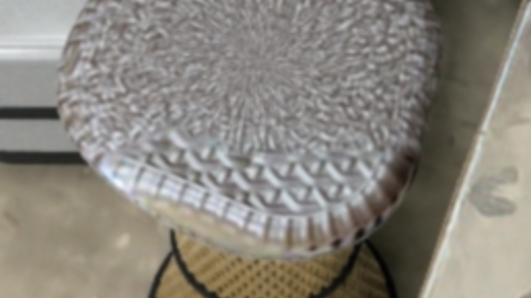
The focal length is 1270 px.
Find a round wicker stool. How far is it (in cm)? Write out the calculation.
Location: (206, 72)
Edge pixels: (76, 148), (402, 201)
Size in the image = sqrt((402 - 76)**2 + (201 - 148)**2) = 330 px
Physical size ~ 24.7 cm
Distance from the camera = focal length * physical size / size in the image = 1270 * 24.7 / 330 = 95.1 cm
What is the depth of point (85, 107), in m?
0.958
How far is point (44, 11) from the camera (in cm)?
130.8
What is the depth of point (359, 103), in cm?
96.1
